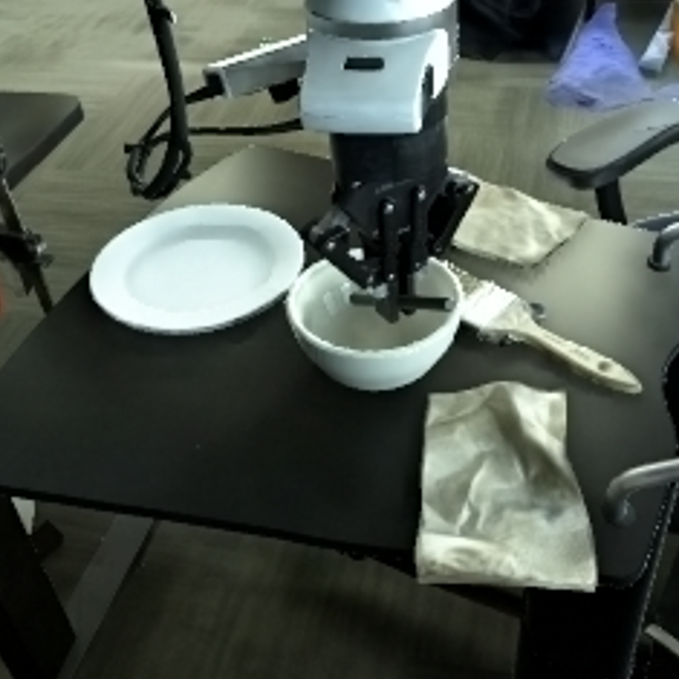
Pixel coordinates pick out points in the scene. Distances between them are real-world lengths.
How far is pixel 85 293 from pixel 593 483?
47.2cm

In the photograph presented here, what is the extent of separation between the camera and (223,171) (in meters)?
0.945

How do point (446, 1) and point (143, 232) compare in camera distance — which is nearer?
point (446, 1)

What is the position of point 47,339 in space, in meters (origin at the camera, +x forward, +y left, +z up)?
(0.748, 0.247, 0.000)

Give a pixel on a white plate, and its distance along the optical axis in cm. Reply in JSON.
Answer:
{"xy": [180, 252], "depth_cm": 82.9}

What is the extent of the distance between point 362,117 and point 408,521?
0.883ft

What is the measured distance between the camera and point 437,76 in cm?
48.3

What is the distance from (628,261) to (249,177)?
1.317ft

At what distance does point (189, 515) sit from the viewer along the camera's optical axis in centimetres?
59.4

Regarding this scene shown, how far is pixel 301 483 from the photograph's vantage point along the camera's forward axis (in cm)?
60.8

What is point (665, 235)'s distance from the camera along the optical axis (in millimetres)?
741

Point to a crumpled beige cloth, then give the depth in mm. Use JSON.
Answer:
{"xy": [507, 512], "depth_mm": 565}

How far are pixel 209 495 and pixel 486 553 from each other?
0.196 meters

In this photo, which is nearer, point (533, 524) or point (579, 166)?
point (533, 524)

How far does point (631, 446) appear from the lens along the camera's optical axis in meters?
0.611

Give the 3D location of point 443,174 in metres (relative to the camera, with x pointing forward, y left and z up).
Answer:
(0.581, -0.070, 0.110)

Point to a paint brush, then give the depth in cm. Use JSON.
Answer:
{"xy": [501, 322], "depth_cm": 70.4}

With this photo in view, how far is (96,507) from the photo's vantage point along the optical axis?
612 mm

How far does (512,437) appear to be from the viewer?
0.610 meters

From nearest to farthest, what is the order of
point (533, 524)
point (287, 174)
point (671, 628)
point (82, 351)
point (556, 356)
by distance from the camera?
point (533, 524)
point (556, 356)
point (82, 351)
point (287, 174)
point (671, 628)
